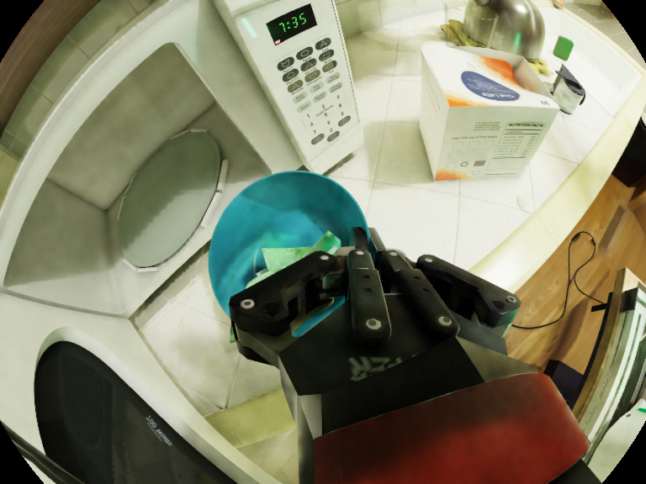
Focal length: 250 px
measured distance the small jar @ (563,87) to the spot at (74,279) = 82.2 centimeters
camera-to-microwave turntable @ (156,192) distance = 34.0 centimeters
est. distance the white box @ (469,118) to the microwave turntable @ (156,192) = 42.5 centimeters
